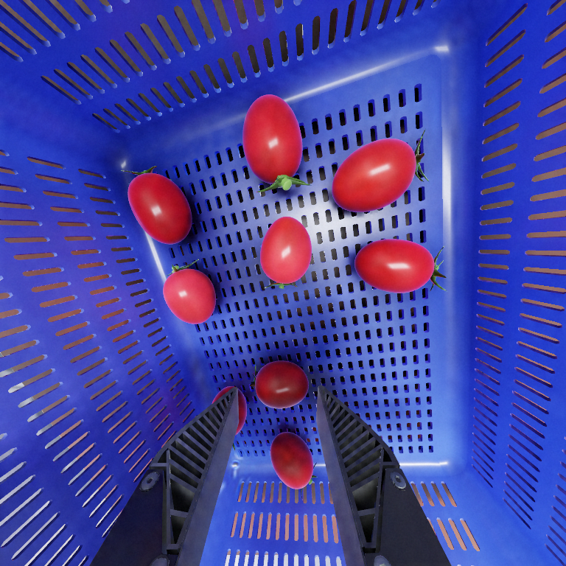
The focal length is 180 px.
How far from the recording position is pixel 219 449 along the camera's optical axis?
0.082m

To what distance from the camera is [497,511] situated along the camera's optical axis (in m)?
0.114

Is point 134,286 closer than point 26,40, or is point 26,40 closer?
point 26,40

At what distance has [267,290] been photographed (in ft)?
0.410

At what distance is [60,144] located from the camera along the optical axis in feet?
0.301

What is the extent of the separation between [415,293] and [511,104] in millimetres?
90

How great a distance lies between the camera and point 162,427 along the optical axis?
121mm

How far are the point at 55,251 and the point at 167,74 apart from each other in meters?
0.099

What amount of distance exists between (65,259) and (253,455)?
0.207 meters

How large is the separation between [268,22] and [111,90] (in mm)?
76

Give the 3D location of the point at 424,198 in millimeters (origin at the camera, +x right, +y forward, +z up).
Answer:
(80, 100, 48)

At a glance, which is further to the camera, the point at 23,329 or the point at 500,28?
the point at 23,329

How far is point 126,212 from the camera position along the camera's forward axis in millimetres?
117

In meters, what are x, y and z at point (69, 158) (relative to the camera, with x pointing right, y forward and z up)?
(-0.114, 0.095, 0.067)

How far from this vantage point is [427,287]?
112mm

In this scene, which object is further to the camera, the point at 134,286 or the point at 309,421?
the point at 309,421

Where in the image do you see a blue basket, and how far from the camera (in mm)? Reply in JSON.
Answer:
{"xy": [479, 452], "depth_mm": 119}

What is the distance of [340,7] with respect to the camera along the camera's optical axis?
69 mm

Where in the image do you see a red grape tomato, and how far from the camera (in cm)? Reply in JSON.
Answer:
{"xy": [269, 387], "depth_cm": 11.2}
